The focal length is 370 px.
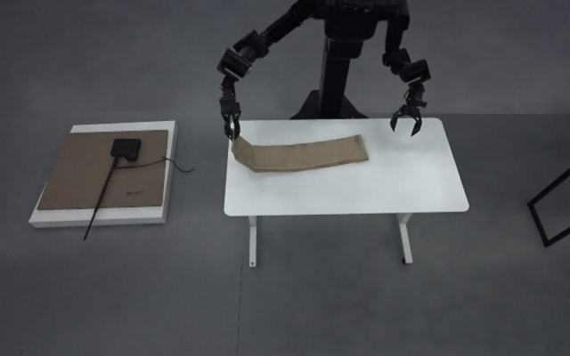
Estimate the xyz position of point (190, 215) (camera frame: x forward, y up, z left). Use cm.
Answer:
(263.4, -27.0, 67.5)

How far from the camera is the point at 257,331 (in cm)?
223.2

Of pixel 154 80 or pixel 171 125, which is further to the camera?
pixel 154 80

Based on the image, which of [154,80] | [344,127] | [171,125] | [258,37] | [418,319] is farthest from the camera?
[154,80]

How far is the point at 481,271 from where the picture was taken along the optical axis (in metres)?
2.447

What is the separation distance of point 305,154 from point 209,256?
1037 millimetres

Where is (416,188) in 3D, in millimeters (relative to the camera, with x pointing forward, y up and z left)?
(1858, -51, -660)

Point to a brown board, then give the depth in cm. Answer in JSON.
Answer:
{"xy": [70, 168], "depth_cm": 270.7}

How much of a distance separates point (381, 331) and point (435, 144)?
1.160 m

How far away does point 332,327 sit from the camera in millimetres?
2248

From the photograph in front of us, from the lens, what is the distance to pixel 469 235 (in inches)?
101.58

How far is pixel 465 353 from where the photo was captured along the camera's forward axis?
218.1cm

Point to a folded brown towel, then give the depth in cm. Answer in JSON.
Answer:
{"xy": [240, 149], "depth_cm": 179.7}

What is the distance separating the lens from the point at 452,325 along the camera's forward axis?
2.265 meters

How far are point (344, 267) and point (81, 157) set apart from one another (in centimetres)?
207.7

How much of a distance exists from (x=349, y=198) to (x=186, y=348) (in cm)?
132.3

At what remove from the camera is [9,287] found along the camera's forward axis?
2.352 m

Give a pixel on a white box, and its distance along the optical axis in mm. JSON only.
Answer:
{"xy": [109, 215], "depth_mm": 2521}

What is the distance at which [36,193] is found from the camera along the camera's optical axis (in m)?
2.714

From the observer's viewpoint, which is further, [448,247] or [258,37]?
[448,247]

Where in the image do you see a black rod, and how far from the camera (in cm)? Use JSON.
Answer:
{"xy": [134, 148], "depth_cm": 274.9}
